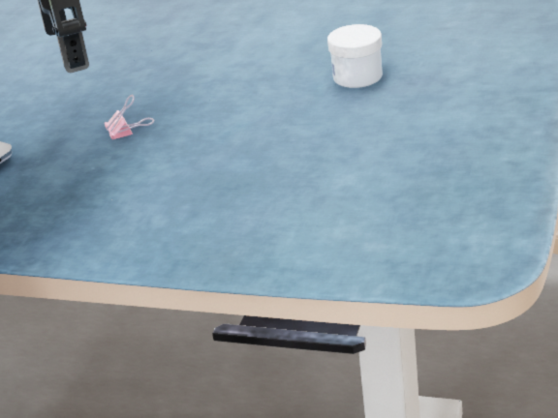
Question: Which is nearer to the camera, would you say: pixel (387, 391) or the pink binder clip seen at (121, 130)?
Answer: the pink binder clip seen at (121, 130)

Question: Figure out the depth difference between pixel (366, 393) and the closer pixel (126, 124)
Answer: 8.7 inches

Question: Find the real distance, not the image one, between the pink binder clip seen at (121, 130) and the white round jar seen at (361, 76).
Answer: 9.5 inches

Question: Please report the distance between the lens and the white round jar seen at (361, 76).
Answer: 47.1 inches

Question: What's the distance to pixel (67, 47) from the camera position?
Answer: 42.0 inches

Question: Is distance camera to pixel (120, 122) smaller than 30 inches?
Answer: nope

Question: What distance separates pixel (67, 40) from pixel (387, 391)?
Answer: 23.1 inches

